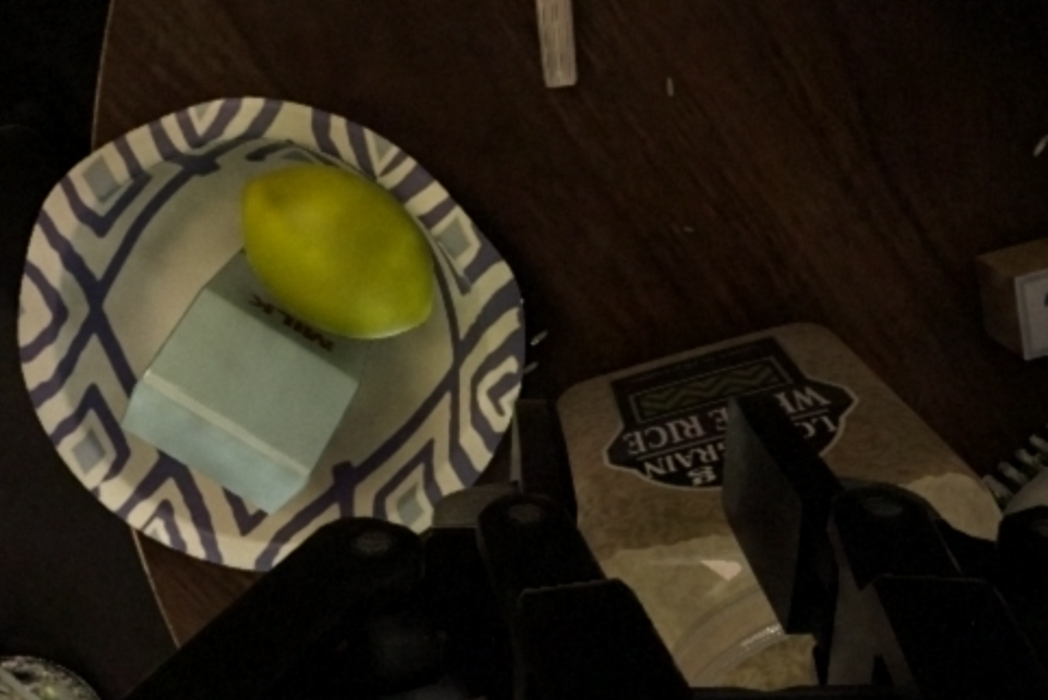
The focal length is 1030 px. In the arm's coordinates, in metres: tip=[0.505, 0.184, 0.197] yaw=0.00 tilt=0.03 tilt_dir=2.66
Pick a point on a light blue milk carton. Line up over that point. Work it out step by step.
Light blue milk carton: pixel (232, 387)
Where the gripper would land: (566, 231)
Offset right in the image ≈ -0.093 m
Offset up in the image ≈ -0.027 m
Image right, in the arm's axes = (cos(yaw), sin(yaw)) = (cos(0.00), sin(0.00)) = (1.000, 0.000)
Image up, in the arm's axes = (-sin(yaw), cos(yaw)) = (0.000, 1.000)
Move = offset right × image right + offset up × image up = -0.093 × (1.000, 0.000) + (-0.027) × (0.000, 1.000) = (-0.093, -0.027) m
New position = tip + move = (0.505, 0.184) + (-0.093, -0.027) = (0.412, 0.157) m
Distance to move = √((-0.093)² + (-0.027)²) = 0.097 m
Already lined up (within 0.02 m)? 0.097 ≥ 0.02, so no
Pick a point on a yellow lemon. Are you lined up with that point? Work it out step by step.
Yellow lemon: pixel (308, 254)
Where the gripper would land: (566, 231)
Offset right in the image ≈ -0.074 m
Offset up in the image ≈ 0.006 m, after correcting for the viewing angle (in raw pixels, the point is below the landing spot)
Image right, in the arm's axes = (cos(yaw), sin(yaw)) = (cos(0.00), sin(0.00)) = (1.000, 0.000)
Image up, in the arm's axes = (-sin(yaw), cos(yaw)) = (0.000, 1.000)
Move = offset right × image right + offset up × image up = -0.074 × (1.000, 0.000) + 0.006 × (0.000, 1.000) = (-0.074, 0.006) m
New position = tip + move = (0.505, 0.184) + (-0.074, 0.006) = (0.431, 0.190) m
Distance to move = √((-0.074)² + 0.006²) = 0.074 m
Lined up (within 0.02 m)? 0.074 ≥ 0.02, so no
